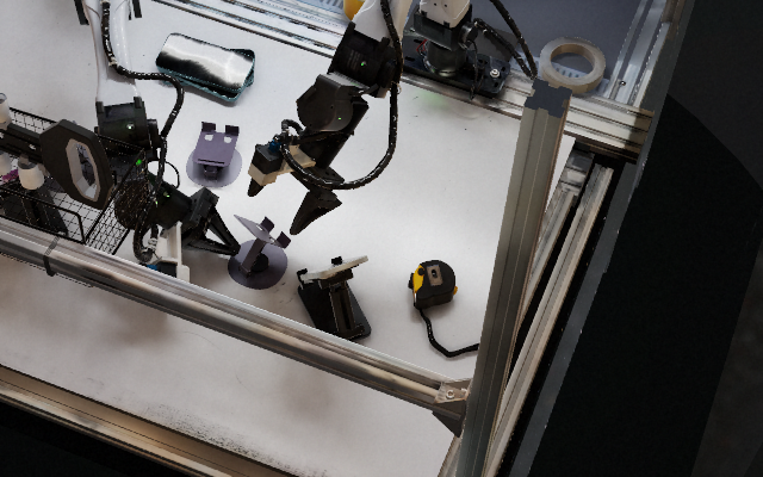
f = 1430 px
<question>Along the viewing direction, how far away is the translucent tape roll near (570, 45)?</question>
<answer>Approx. 2.31 metres.</answer>
<question>Let me know the length of the phone near (196, 54).</question>
<answer>Approx. 0.15 metres.</answer>
